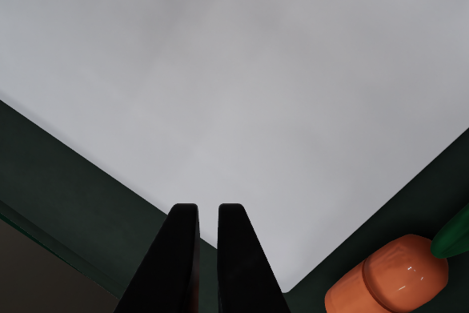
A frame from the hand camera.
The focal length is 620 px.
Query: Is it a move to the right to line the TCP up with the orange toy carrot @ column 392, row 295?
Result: yep
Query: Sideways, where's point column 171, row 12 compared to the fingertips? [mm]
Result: left: 33 millimeters
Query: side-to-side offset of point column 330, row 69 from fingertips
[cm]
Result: right: 5.7 centimeters
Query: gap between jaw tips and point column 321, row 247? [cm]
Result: 32.3 centimeters
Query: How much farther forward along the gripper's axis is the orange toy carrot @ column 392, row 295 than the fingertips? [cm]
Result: 12.8 centimeters
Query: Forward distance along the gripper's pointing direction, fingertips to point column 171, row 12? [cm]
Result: 23.7 centimeters
